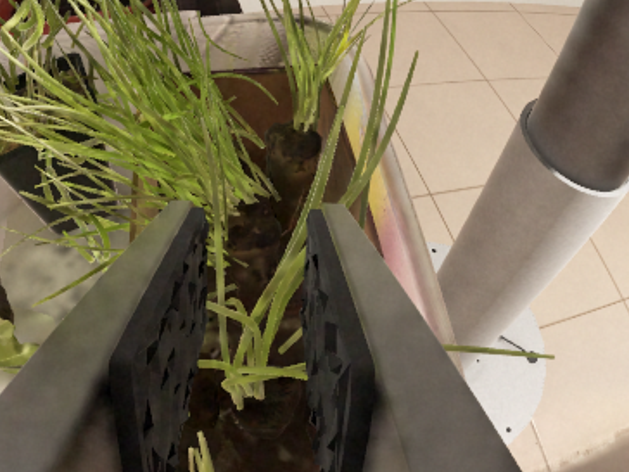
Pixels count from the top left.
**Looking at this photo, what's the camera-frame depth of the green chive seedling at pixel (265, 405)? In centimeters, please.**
20.0 centimeters

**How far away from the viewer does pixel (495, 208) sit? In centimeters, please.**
65.0 centimeters

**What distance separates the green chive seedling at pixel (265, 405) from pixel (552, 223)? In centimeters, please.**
49.5 centimeters

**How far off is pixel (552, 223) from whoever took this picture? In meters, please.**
0.585 meters

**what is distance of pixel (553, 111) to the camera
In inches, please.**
20.4 inches

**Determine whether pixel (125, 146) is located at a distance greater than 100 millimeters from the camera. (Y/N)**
Y

